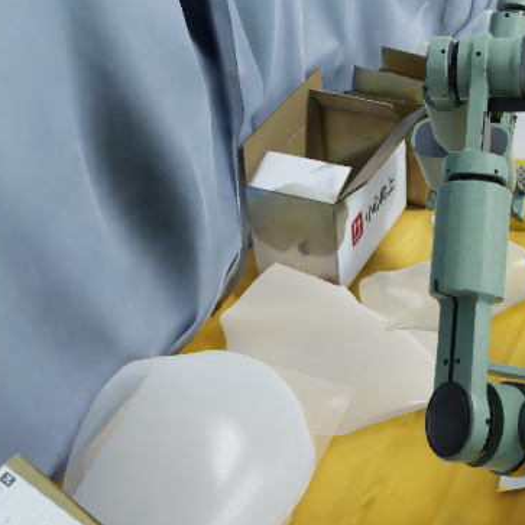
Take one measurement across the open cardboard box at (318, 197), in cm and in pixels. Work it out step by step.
Real span: about 25.1 cm
Endpoints: (303, 271), (341, 94)
Apparent span = sqrt((341 - 303)^2 + (271 - 94)^2) = 181 px
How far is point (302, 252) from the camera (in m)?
1.346
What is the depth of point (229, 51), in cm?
110.9
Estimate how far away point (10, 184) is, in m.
0.906
